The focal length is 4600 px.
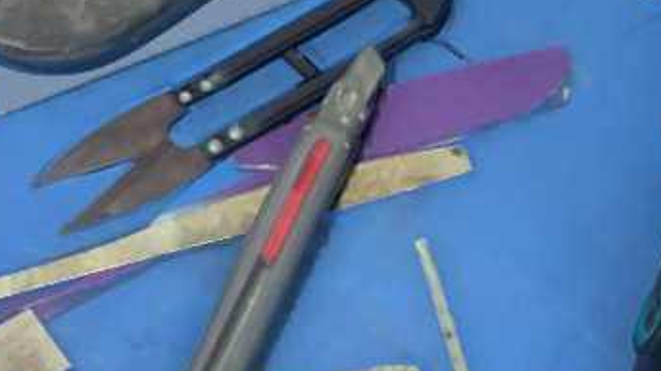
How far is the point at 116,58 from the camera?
46.38 inches

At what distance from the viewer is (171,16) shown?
1.18 metres

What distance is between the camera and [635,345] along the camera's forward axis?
1139 mm

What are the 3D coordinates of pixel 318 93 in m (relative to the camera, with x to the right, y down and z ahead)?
(-0.003, -0.024, 1.183)

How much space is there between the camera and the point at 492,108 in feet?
3.89

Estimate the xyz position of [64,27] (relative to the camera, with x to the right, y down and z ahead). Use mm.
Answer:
(-67, -40, 1166)

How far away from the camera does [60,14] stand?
1.17 metres

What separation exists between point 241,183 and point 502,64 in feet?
0.25

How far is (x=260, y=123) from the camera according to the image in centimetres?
117.9

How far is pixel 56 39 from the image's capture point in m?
1.17

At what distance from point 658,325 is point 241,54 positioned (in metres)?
0.14

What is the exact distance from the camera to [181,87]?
3.877 feet

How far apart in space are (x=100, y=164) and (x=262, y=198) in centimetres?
4.2
